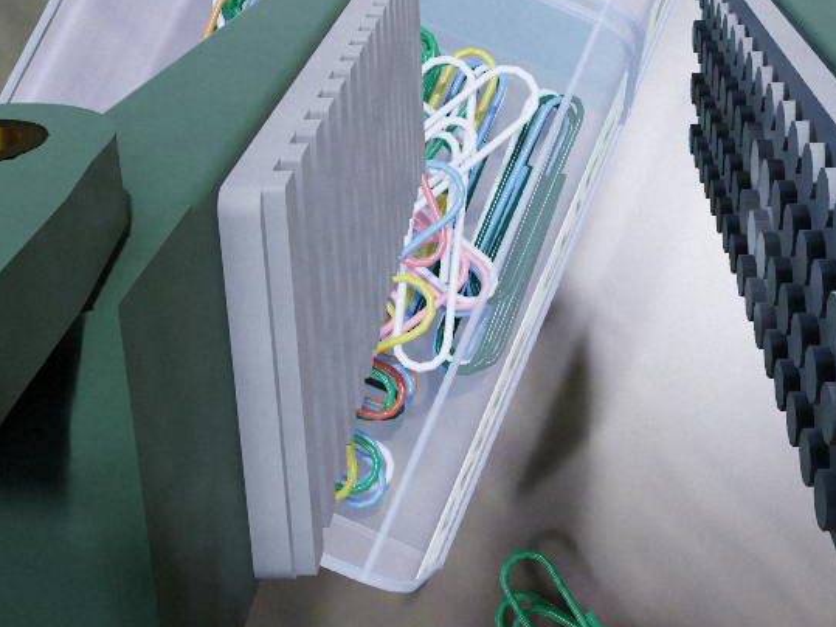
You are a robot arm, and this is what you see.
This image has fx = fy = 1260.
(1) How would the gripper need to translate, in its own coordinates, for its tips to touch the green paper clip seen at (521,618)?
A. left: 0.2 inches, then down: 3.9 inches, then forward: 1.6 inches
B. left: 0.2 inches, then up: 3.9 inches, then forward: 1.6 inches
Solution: A.
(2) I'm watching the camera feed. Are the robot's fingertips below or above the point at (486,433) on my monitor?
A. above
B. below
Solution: A.
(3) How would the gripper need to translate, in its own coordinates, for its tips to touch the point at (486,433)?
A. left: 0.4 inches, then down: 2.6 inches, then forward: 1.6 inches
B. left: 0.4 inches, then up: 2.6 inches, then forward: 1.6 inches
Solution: A.
